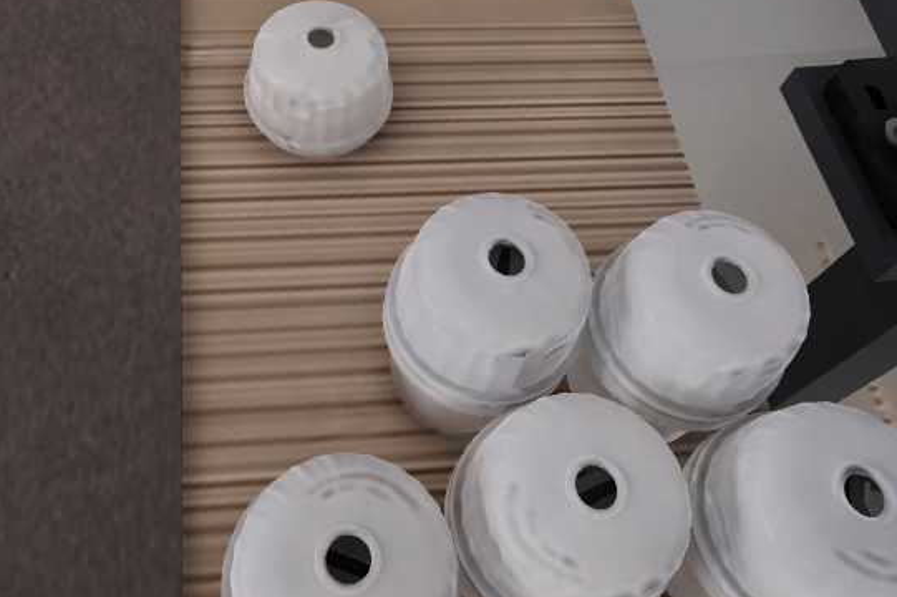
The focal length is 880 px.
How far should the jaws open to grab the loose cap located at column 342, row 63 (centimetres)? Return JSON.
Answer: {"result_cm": 4.8}
